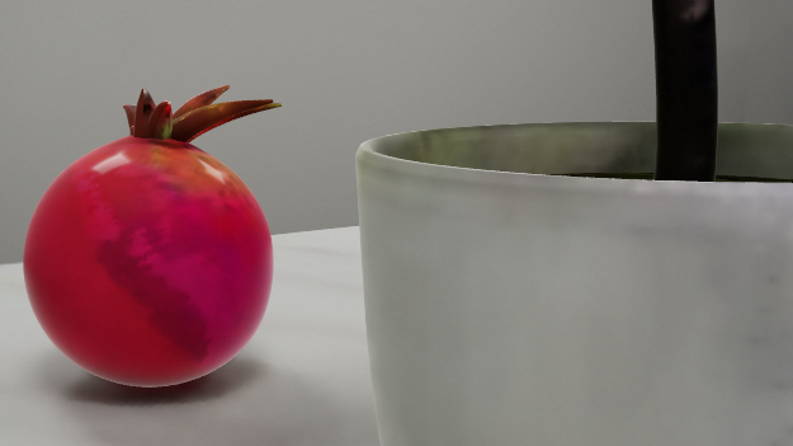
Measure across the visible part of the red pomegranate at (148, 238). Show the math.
True size ≈ 8.1 cm
Opposite edges: (142, 387), (155, 104)
Size in pixels = √((155 - 142)² + (387 - 104)²) = 283 px
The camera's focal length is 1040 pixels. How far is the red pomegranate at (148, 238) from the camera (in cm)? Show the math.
Distance from the camera = focal length · true size / size in pixels = 1040 · 8.1 / 283 = 29.8 cm
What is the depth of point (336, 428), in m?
0.278
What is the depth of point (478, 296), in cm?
12.8
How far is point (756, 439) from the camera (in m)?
0.117
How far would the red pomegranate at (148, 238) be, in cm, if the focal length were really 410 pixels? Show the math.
Distance from the camera = focal length · true size / size in pixels = 410 · 8.1 / 283 = 11.7 cm
